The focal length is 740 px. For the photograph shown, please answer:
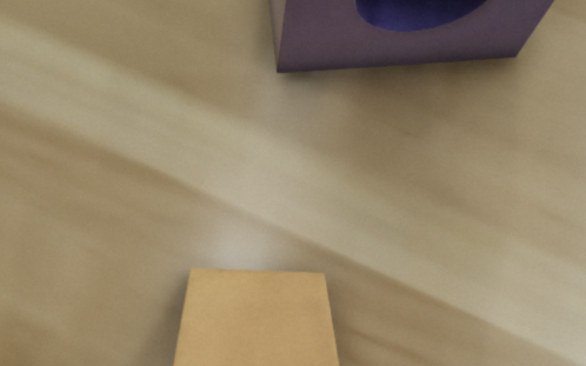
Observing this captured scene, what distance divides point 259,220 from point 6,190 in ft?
0.24

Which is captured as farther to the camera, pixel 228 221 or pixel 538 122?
pixel 538 122

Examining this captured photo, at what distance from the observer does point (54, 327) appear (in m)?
0.19

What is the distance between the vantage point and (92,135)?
21.6 centimetres

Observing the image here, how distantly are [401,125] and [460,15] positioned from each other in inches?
1.37

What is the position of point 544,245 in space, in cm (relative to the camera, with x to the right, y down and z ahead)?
(7.0, 1.8, 21.3)

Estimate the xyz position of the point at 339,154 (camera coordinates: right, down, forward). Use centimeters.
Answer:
(1.3, -0.8, 21.9)

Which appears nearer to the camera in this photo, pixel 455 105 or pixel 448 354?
pixel 448 354

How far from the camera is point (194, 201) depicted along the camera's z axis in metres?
0.21

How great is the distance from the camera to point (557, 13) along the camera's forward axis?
24.5 cm

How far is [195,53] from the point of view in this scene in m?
0.23

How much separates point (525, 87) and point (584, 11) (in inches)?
1.41

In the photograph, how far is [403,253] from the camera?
209 millimetres

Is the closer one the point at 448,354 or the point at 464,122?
the point at 448,354

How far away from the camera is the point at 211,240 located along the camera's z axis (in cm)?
20.6

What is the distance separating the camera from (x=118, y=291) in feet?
0.65

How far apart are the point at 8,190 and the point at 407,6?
12.7cm

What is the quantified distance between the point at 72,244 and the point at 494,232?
11.9 cm

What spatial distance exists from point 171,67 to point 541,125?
11.3 centimetres

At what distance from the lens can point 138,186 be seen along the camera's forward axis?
0.21 m

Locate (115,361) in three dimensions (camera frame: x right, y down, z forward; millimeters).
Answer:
(-47, 47, 190)
